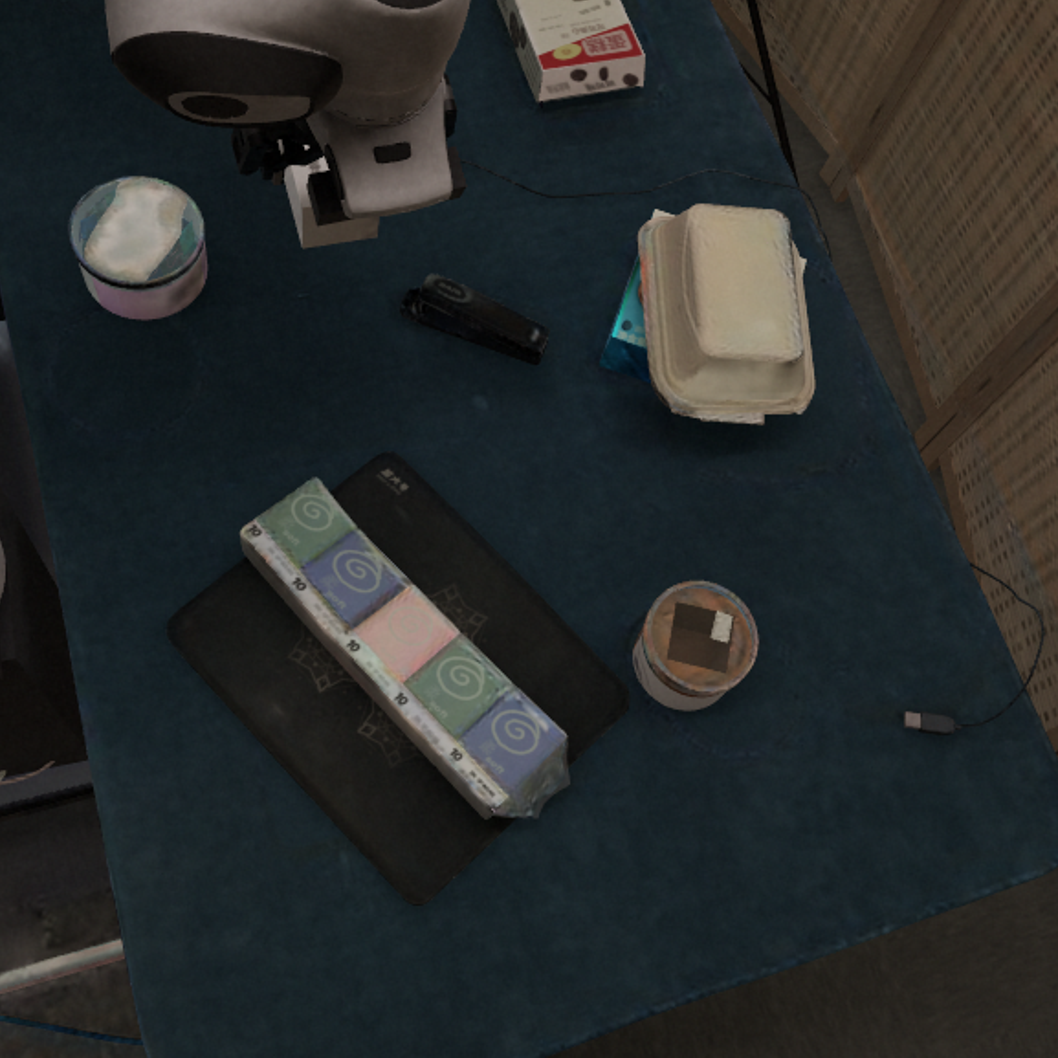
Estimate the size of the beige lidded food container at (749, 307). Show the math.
Actual size ≈ 17.9 cm
Edge pixels: (713, 205), (737, 423)
Apparent size = sqrt((737 - 713)^2 + (423 - 205)^2) = 219 px
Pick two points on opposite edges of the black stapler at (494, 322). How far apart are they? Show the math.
Actual size ≈ 13.0 cm
Edge pixels: (406, 291), (548, 342)
Apparent size = sqrt((548 - 406)^2 + (342 - 291)^2) = 151 px
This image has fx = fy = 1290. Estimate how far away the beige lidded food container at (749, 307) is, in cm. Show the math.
Depth = focal length * actual size / apparent size = 1290 * 17.9 / 219 = 105.4 cm
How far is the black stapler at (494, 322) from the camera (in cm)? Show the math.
Depth = focal length * actual size / apparent size = 1290 * 13.0 / 151 = 111.1 cm
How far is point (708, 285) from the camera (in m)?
1.016
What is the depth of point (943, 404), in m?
1.924
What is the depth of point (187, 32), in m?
0.604
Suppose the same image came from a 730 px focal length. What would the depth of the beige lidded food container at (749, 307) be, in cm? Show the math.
Depth = focal length * actual size / apparent size = 730 * 17.9 / 219 = 59.7 cm
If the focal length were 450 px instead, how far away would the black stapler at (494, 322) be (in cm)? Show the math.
Depth = focal length * actual size / apparent size = 450 * 13.0 / 151 = 38.7 cm
